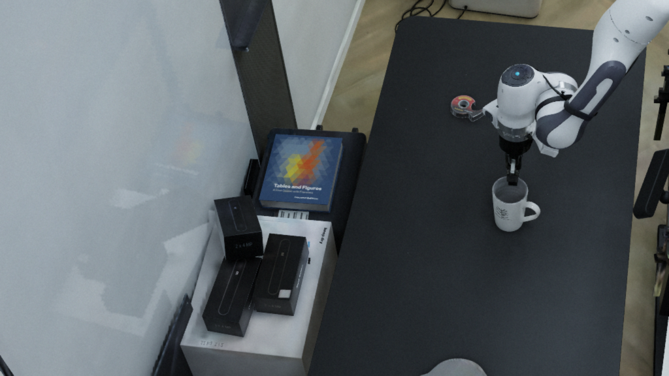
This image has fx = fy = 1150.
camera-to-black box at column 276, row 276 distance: 2.98 m.
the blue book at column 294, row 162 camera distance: 3.33 m.
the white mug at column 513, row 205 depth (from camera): 2.73 m.
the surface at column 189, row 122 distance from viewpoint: 2.89 m.
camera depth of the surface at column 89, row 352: 2.53 m.
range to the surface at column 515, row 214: 2.76 m.
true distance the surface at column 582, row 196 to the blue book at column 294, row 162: 0.87 m.
